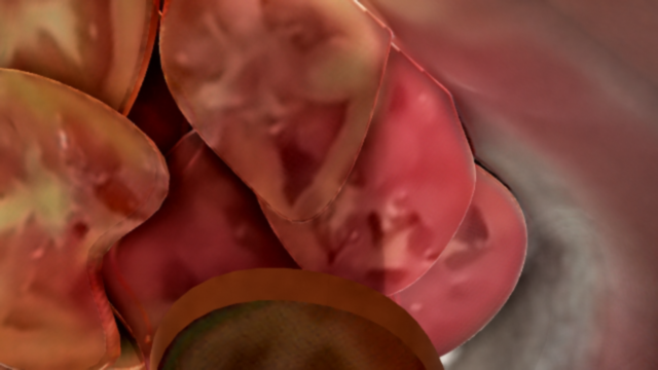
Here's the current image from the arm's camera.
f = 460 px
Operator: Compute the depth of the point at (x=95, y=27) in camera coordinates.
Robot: 0.103 m
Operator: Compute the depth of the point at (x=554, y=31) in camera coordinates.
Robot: 0.074 m
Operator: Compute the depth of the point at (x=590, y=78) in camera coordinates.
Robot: 0.078 m
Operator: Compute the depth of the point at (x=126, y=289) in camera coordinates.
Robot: 0.115 m
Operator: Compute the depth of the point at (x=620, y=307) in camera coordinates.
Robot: 0.135 m
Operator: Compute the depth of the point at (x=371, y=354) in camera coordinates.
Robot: 0.085 m
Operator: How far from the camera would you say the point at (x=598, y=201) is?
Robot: 0.122 m
